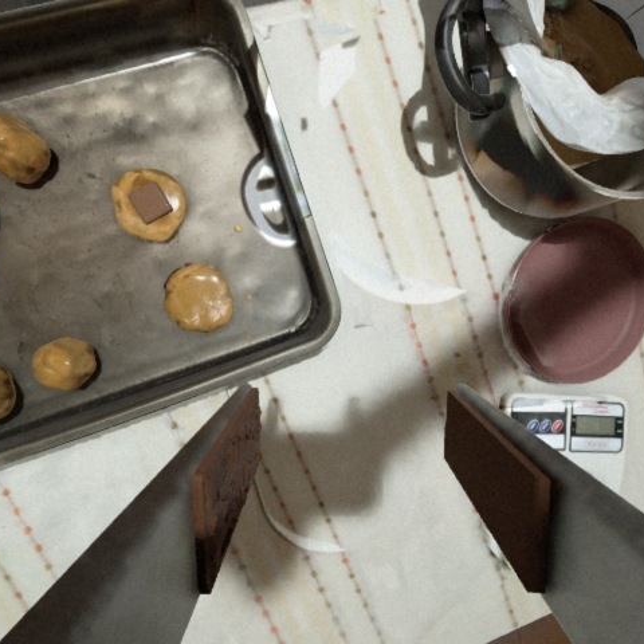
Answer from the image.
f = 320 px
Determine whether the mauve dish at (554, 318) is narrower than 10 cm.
Nope.
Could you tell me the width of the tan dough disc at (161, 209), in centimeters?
Best guess: 5.9 cm.
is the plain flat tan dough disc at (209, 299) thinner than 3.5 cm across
Nope.
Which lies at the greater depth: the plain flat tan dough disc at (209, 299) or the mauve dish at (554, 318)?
The mauve dish sits farther back.
